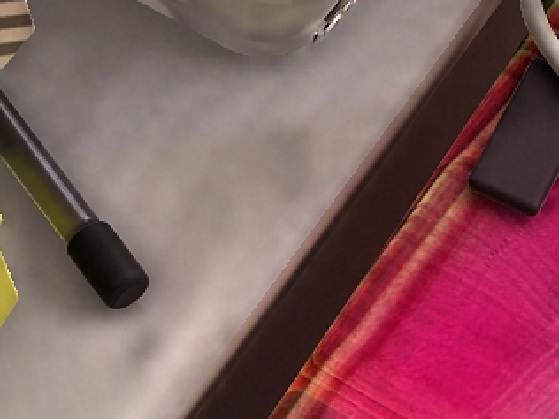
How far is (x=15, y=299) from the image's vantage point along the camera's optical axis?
91.5 cm

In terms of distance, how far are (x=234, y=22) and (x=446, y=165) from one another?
0.086 m

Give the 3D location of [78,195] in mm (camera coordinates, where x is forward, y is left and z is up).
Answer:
(920, 66, 5)

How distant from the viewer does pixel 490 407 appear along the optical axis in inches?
35.24

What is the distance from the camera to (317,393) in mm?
900

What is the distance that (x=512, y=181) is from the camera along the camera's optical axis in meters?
0.916

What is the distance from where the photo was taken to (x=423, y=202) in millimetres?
925

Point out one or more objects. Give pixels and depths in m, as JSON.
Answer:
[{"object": "dark cylindrical rod", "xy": [29, 172], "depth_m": 0.922}, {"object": "small dark block", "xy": [538, 115], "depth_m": 0.925}, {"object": "marker pen cap", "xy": [114, 269], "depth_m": 0.903}]

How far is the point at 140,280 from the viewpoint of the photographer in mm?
904

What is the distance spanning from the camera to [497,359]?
901mm

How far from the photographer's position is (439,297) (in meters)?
0.911

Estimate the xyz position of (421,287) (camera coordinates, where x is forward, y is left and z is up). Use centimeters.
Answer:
(91.2, -4.6, -2.5)
